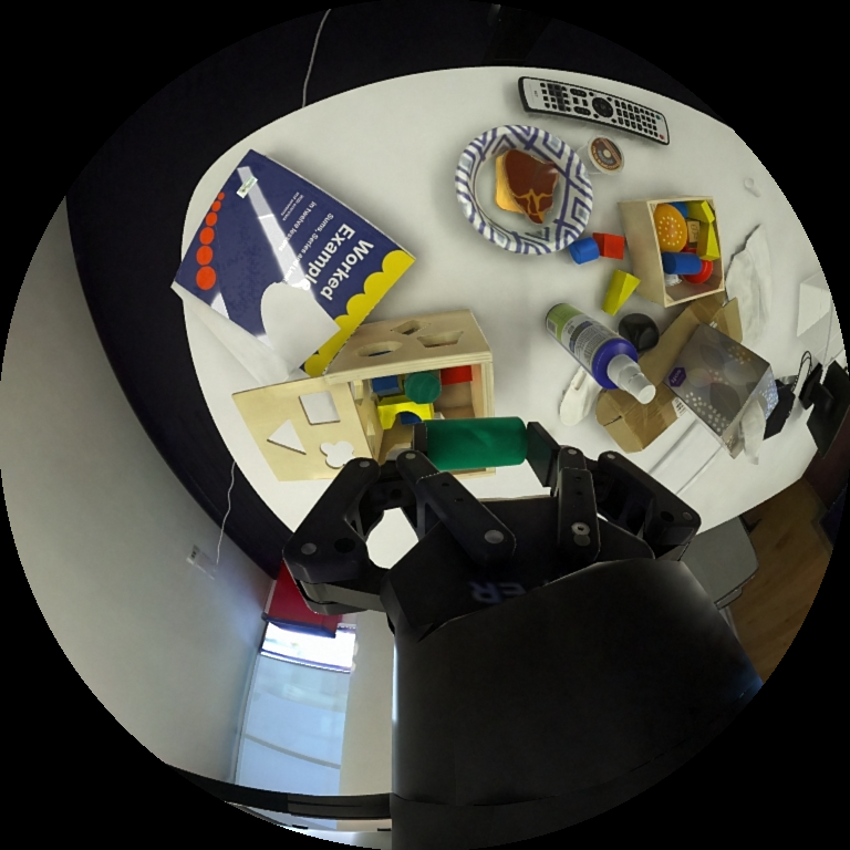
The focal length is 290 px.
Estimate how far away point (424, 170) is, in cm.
23.7
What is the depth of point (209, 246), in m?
0.229
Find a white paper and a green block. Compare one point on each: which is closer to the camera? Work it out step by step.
White paper: pixel (307, 322), depth ≈ 30.1 cm
Green block: pixel (511, 443), depth ≈ 16.1 cm
Compare the depths: 16.1 < 30.1
Closer to the camera: green block
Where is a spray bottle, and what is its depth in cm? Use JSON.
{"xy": [594, 344], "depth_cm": 22.9}
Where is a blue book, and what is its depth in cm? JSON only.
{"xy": [223, 262], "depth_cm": 24.4}
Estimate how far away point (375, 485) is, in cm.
11.2
